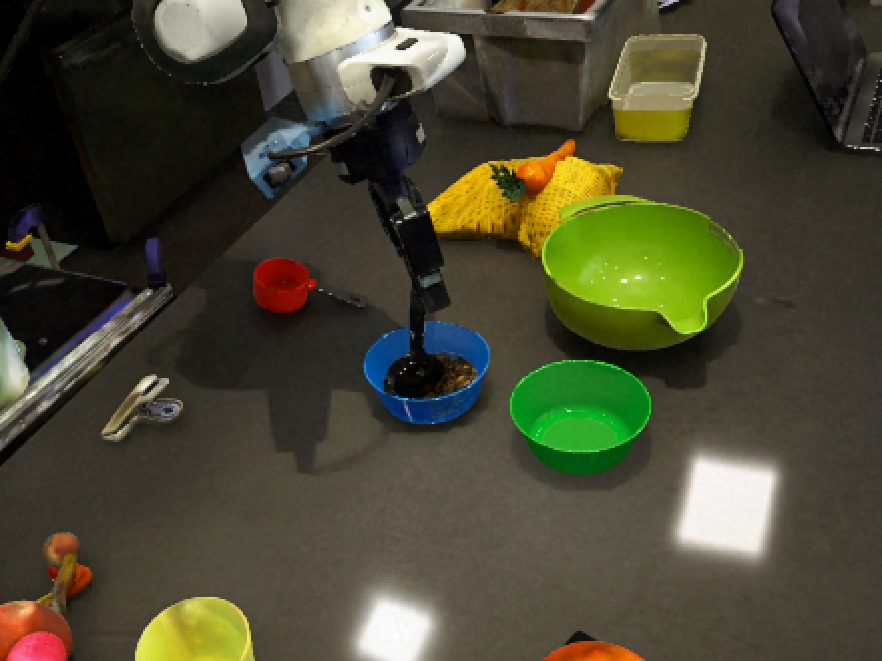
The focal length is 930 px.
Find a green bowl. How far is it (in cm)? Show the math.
Position in the image: (624, 263)
Endpoints: (541, 255), (732, 295)
Size in pixels = sqrt((732 - 541)^2 + (295 - 255)^2) = 195 px
True size: about 18.9 cm
Depth = focal length * true size / size in pixels = 930 * 18.9 / 195 = 90.1 cm
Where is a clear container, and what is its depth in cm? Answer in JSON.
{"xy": [638, 86], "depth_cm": 137.7}
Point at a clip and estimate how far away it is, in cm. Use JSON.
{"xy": [162, 415], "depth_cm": 92.4}
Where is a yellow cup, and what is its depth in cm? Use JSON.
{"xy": [174, 660], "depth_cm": 66.0}
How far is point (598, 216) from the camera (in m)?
0.968
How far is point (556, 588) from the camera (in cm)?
71.5
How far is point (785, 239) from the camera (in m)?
1.028
